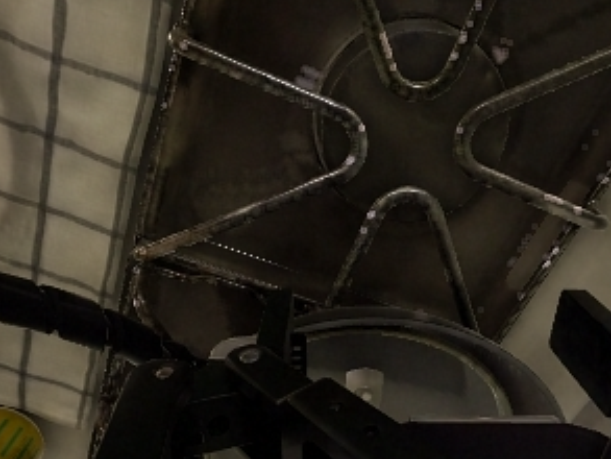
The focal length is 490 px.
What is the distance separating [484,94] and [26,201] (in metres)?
0.230

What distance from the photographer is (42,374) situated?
0.973ft

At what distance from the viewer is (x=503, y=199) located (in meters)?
0.277

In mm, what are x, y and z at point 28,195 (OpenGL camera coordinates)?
(-141, 16, -255)

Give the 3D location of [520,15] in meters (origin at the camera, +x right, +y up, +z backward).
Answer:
(0.102, 0.099, -0.245)

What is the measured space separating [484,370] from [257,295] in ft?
0.418

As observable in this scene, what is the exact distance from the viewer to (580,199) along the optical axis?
0.258 metres

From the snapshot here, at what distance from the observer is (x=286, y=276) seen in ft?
0.942

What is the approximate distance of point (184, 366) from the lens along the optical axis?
0.106 m

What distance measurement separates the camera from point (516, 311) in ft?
0.901

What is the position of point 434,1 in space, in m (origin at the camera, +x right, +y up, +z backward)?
(0.060, 0.102, -0.239)

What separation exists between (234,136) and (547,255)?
0.183m

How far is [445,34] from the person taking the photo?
21.9 cm

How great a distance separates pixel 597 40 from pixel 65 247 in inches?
11.36

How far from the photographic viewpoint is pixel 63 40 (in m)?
0.227

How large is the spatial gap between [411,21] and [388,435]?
0.675ft

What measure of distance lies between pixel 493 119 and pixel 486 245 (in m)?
0.085

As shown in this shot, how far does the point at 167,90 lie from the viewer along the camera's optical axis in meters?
0.236
